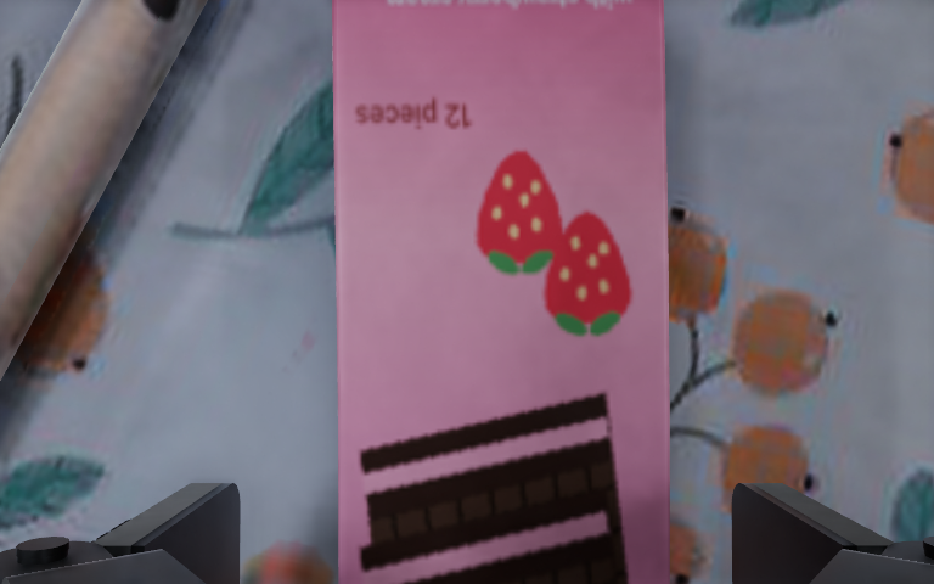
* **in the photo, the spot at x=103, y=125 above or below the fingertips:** Above.
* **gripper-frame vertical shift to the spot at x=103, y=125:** Up by 7 cm.
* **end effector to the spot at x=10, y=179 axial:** 1 cm.
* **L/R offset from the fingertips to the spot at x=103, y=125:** Left by 7 cm.
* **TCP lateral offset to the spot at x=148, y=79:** Left by 7 cm.
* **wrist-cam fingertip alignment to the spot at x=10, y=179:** Left by 9 cm, up by 6 cm.
